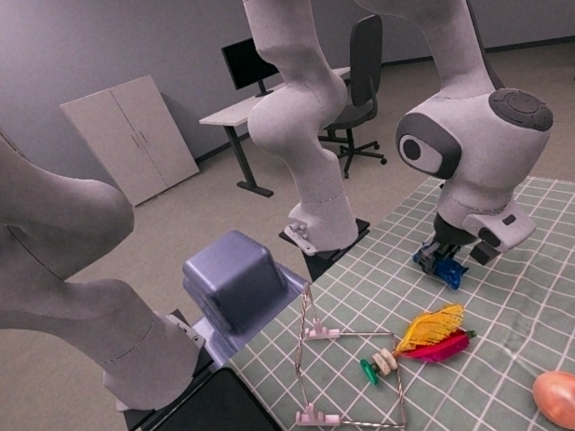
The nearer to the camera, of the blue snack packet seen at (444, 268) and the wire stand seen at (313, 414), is the wire stand.
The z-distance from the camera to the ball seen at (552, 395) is thirty-two centimetres.
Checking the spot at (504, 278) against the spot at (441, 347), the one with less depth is the spot at (441, 347).
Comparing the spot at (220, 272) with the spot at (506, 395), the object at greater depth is the spot at (220, 272).
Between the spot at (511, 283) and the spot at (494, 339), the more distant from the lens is the spot at (511, 283).
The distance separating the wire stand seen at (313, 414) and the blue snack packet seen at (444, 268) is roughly thirty-six centimetres.
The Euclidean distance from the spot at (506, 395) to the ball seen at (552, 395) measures six centimetres.
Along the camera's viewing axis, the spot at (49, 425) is one hundred thirty-nine centimetres out.
